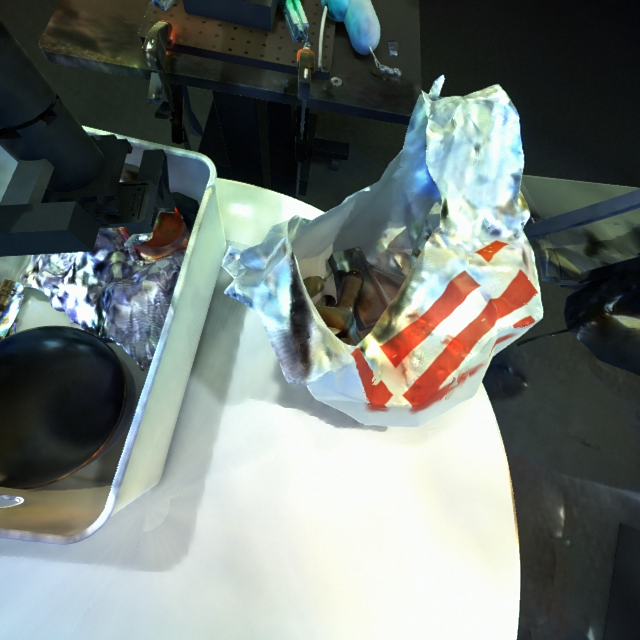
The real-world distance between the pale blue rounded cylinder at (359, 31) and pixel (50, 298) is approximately 62cm.
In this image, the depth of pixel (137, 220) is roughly 27cm.
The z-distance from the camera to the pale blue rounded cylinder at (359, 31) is 50cm.
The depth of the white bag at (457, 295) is 33cm.
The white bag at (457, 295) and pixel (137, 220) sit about 33cm from each other.
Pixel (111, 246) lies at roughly 37cm from the camera.
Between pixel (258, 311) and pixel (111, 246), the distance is 25cm.
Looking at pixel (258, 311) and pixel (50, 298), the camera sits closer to pixel (258, 311).
